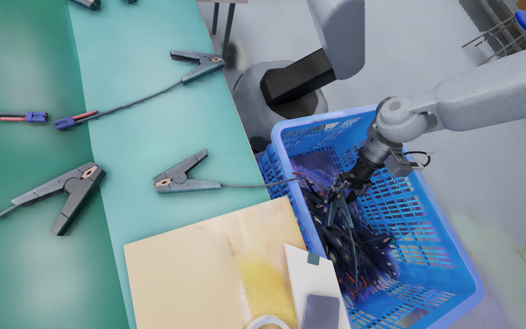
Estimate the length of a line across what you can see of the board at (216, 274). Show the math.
Actual size ≈ 26.4 cm
Edge pixels: (130, 289), (286, 263)
Size in the image = √((286 - 130)² + (289 - 263)²) = 158 px
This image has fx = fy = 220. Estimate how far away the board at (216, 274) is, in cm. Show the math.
Distance from the camera = focal length × actual size / size in the image = 220 × 26.4 / 158 = 36.8 cm
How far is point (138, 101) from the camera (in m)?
0.46
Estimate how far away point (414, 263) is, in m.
0.78
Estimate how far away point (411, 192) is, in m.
0.72
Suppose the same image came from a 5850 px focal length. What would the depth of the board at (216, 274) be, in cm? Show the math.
Distance from the camera = focal length × actual size / size in the image = 5850 × 26.4 / 158 = 977.5 cm
